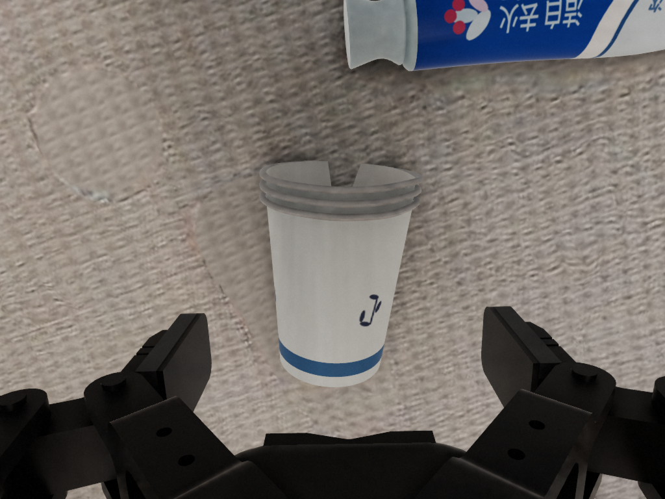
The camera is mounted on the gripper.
* **estimated depth of the white paper cup located at (x=347, y=317) (inches):** 8
* **point (x=54, y=59) distance from lens (inches):** 9
* **the white paper cup located at (x=347, y=317) to point (x=120, y=481) straight line (inches):** 5
* **closer to viewer point (x=479, y=16) vs point (x=252, y=237):** point (x=479, y=16)
